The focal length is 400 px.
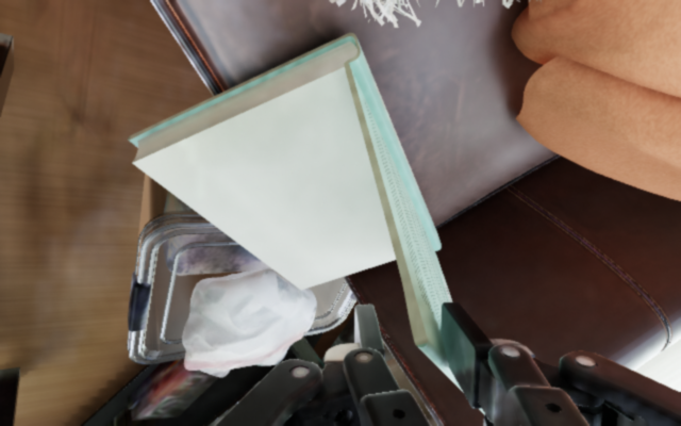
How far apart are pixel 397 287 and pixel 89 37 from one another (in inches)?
22.84

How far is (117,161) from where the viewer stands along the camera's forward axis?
0.747m

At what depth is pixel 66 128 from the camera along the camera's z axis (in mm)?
672

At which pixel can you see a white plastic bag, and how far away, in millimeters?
(238,337), 615 millimeters

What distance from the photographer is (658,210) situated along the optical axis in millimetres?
417

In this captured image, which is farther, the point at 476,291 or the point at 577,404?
the point at 476,291

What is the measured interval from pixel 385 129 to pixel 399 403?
0.616 feet

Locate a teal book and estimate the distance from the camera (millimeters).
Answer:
[308, 129], 244 millimeters

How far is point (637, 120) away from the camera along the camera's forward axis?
0.773ft

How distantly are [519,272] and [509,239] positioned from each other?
4.1 centimetres

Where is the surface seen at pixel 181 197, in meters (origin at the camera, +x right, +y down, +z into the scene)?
(-0.111, -0.011, 0.279)

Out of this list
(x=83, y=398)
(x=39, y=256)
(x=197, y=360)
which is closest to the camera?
(x=197, y=360)

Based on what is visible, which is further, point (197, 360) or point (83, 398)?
point (83, 398)

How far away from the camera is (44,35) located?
1.889 ft

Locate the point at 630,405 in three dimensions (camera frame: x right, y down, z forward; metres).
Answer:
(0.071, 0.047, 0.098)

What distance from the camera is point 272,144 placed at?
0.250m

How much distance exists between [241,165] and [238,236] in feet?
0.280

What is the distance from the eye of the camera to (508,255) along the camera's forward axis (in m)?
0.443

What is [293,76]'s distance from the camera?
0.743 ft
